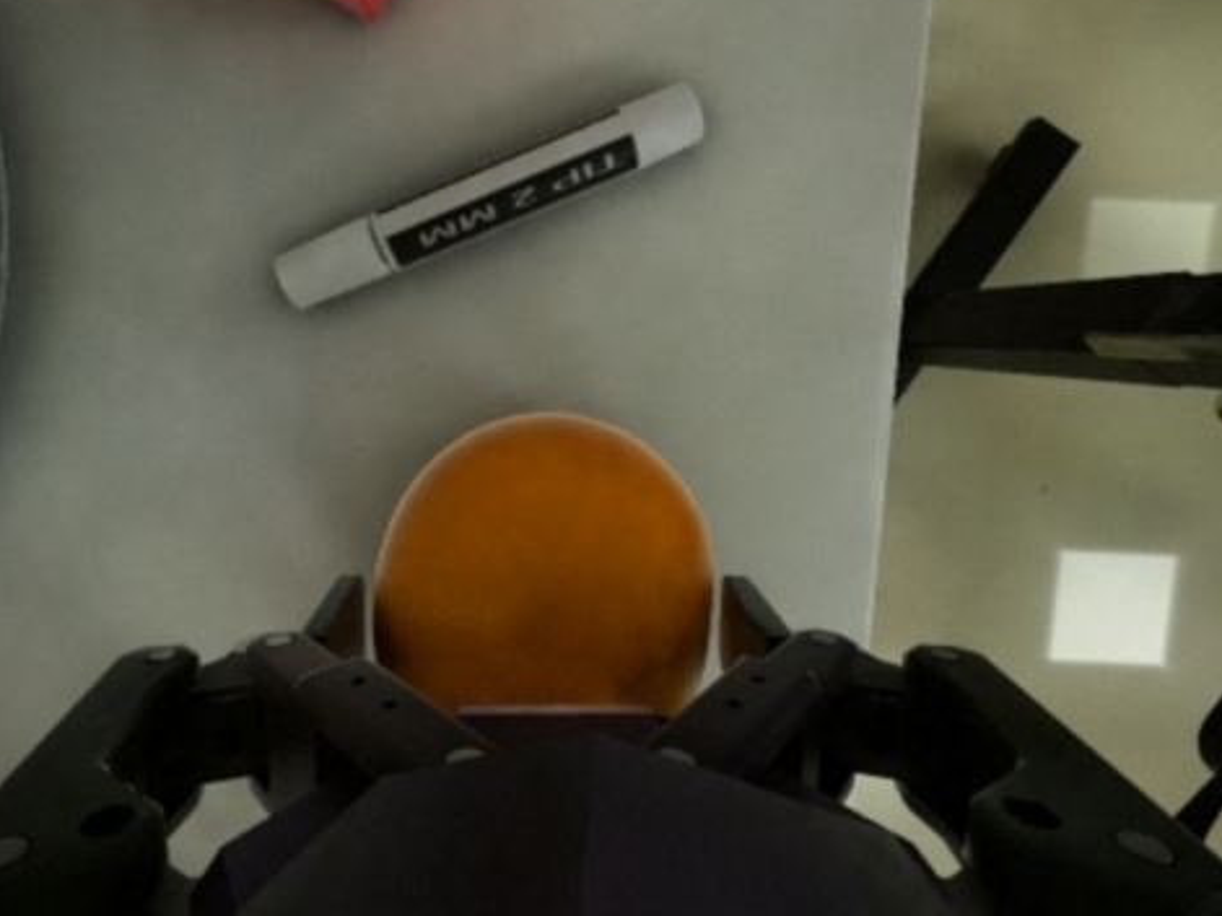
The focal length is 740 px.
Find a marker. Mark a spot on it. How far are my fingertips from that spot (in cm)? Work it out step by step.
Where the fingertips would meet: at (541, 598), depth: about 19.3 cm
Marker: at (590, 151), depth: about 19.4 cm
Ahead = object depth - fingertip depth = 19.4 - 19.3 = 0.1 cm
Right of the fingertips: about 1.3 cm
Down from the fingertips: about -11.6 cm
Total distance = sqrt(ahead^2 + right^2 + down^2) = sqrt(0.1^2 + 1.3^2 + (-11.6)^2) = 11.7 cm
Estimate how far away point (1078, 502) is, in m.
1.09
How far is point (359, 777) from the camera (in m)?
0.10
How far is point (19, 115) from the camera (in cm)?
20.9
